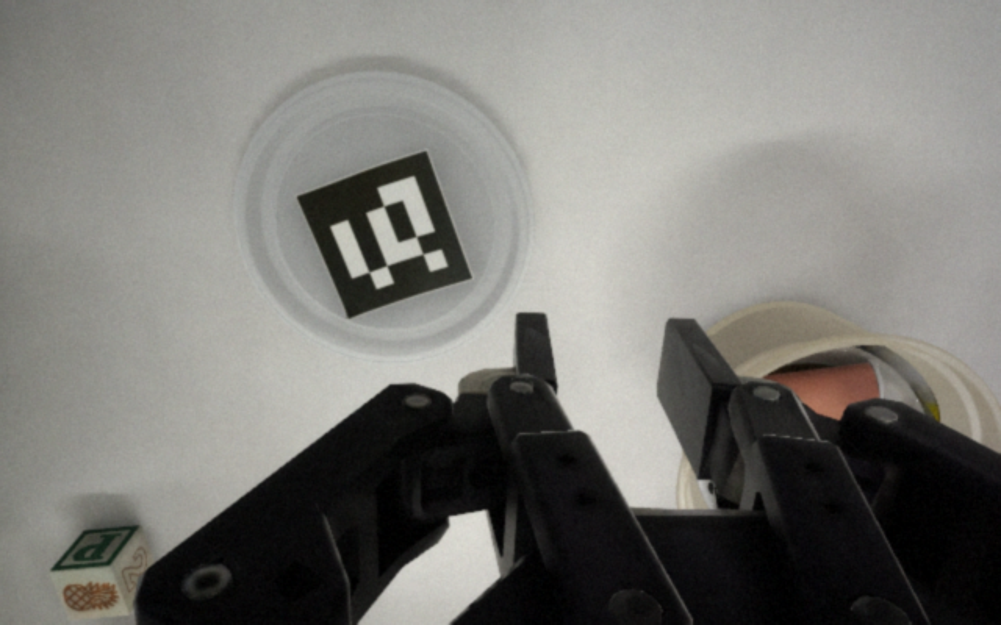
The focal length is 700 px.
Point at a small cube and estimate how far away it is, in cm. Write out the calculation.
Location: (102, 566)
Edges: (98, 529), (106, 617)
Apparent size = sqrt((106 - 98)^2 + (617 - 529)^2) = 88 px
Physical size: about 4.1 cm
Distance from the camera = focal length * physical size / apparent size = 700 * 4.1 / 88 = 32.6 cm
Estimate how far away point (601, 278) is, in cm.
29.7
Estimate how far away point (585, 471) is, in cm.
9.4
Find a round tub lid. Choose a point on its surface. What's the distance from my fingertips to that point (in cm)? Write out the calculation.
Where the fingertips would meet: pixel (601, 352), depth: about 17.2 cm
Round tub lid: pixel (341, 171), depth: about 27.7 cm
Forward = object depth - fingertip depth = 27.7 - 17.2 = 10.5 cm
Right of the fingertips: about -8.7 cm
Down from the fingertips: about -6.6 cm
Total distance = sqrt(forward^2 + right^2 + down^2) = sqrt(10.5^2 + (-8.7)^2 + (-6.6)^2) = 15.1 cm
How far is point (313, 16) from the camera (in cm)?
26.1
